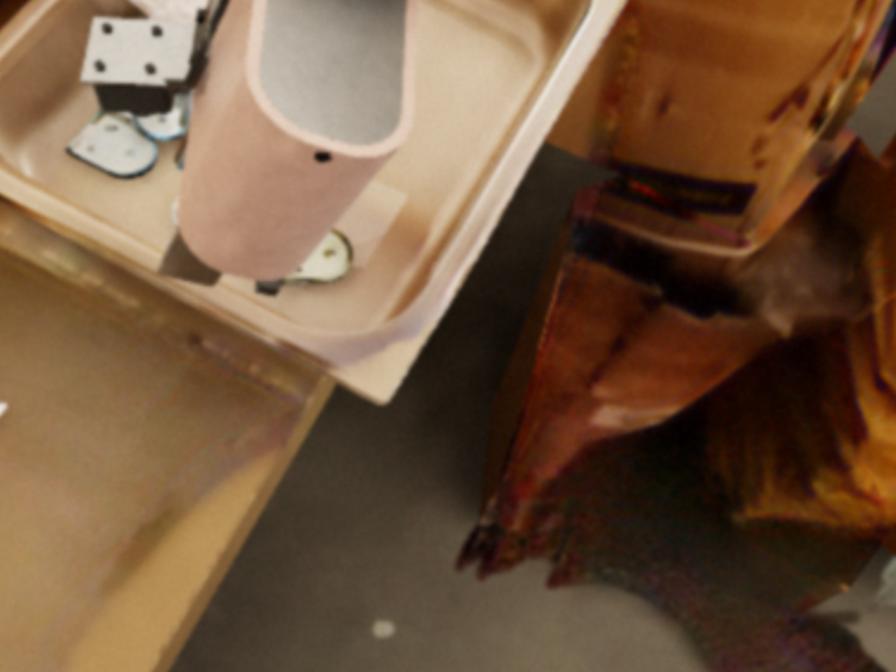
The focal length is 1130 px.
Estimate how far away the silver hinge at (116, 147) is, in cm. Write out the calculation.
Physical span ≈ 4.5 cm
Opposite edges: (81, 129), (154, 166)
Span in pixels = √((154 − 81)² + (166 − 129)²) = 82 px
Distance = focal length × physical span / span in pixels = 1130 × 4.5 / 82 = 62.0 cm
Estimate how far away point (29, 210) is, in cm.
52.3
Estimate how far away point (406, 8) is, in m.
0.34
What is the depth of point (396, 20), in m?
0.34
